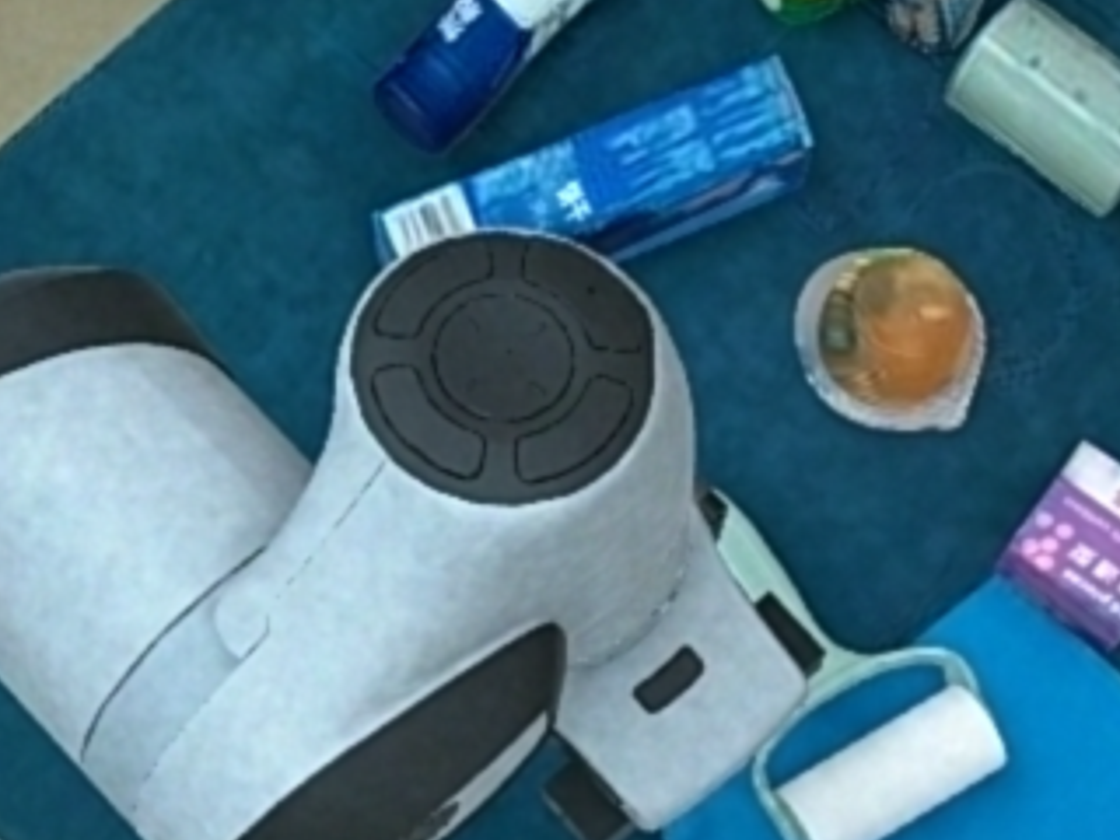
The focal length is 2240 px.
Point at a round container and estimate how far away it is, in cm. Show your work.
Location: (866, 337)
Opposite edges: (795, 339), (983, 339)
Apparent size = 983 - 795 = 188 px
Actual size: about 9.2 cm
Depth = focal length * actual size / apparent size = 2240 * 9.2 / 188 = 109.6 cm
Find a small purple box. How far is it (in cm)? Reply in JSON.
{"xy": [1090, 572], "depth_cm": 102.7}
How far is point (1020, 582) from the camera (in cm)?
106.2
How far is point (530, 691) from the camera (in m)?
0.539
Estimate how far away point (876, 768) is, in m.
1.010
